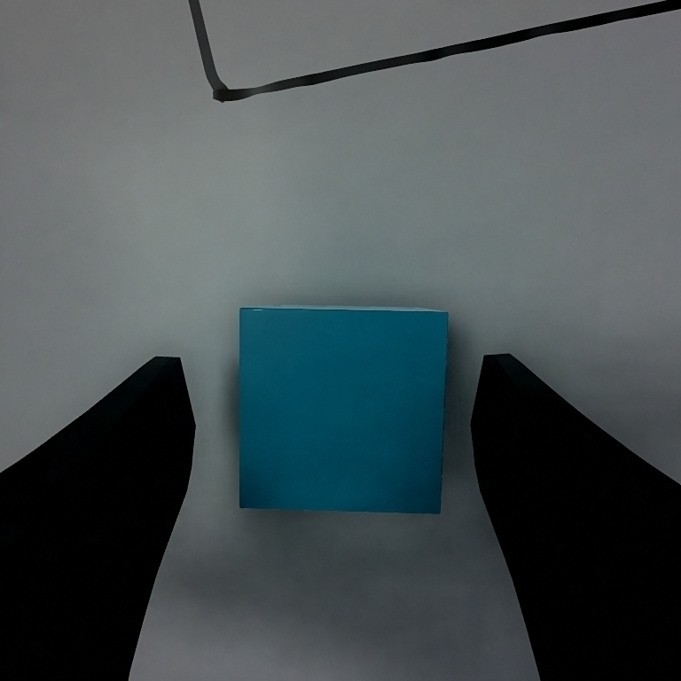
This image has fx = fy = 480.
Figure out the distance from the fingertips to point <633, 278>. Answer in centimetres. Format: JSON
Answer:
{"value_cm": 8.7}
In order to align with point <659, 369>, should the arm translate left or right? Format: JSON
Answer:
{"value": "right"}
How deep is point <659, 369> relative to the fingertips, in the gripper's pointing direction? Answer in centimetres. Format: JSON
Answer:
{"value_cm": 2.1}
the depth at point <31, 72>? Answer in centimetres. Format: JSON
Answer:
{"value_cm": 12.9}
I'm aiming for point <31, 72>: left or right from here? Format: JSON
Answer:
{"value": "left"}
